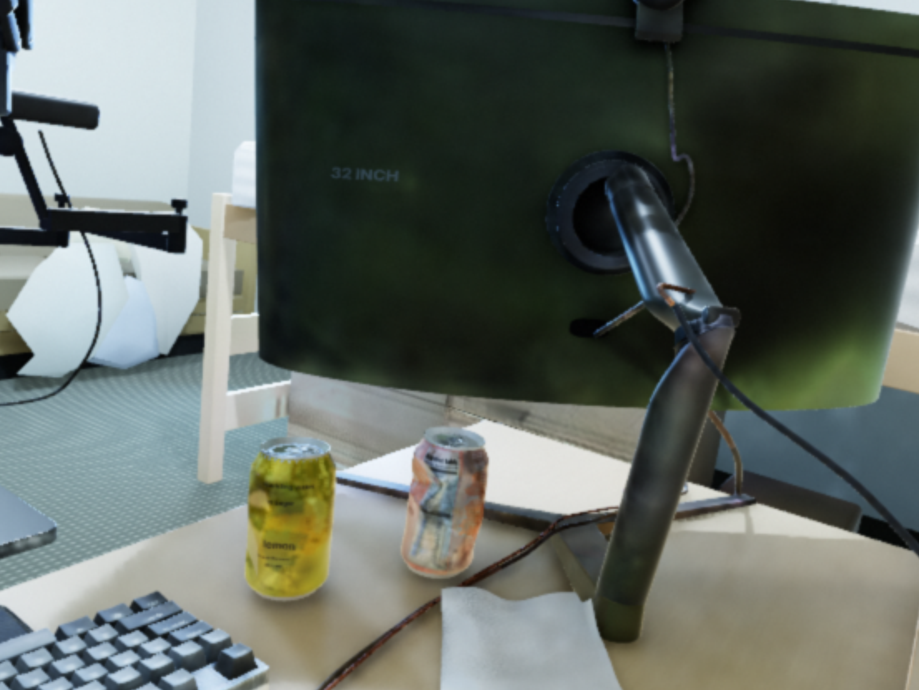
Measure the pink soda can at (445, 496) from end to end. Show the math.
Actual size ≈ 13.1 cm
Edge pixels: (435, 578), (455, 427)
Size in pixels = √((455 − 435)² + (578 − 427)²) = 152 px
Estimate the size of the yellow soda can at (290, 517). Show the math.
Actual size ≈ 12.5 cm
Edge pixels: (285, 599), (295, 437)
Size in pixels = √((295 − 285)² + (599 − 437)²) = 162 px
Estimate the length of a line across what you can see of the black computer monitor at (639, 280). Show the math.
Actual size ≈ 69.3 cm
Edge pixels: (256, 190), (892, 340)
Size in pixels = √((892 − 256)² + (340 − 190)²) = 653 px
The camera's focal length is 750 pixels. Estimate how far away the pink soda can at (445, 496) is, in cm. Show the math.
Depth = focal length × actual size / size in pixels = 750 × 13.1 / 152 = 64.6 cm
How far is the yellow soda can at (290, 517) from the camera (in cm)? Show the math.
Depth = focal length × actual size / size in pixels = 750 × 12.5 / 162 = 57.9 cm
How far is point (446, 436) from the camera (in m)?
0.683
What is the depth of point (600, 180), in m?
0.704
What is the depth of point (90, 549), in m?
2.057
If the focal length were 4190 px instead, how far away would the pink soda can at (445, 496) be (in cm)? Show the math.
Depth = focal length × actual size / size in pixels = 4190 × 13.1 / 152 = 361.1 cm
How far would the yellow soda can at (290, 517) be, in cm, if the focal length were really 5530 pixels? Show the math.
Depth = focal length × actual size / size in pixels = 5530 × 12.5 / 162 = 426.7 cm
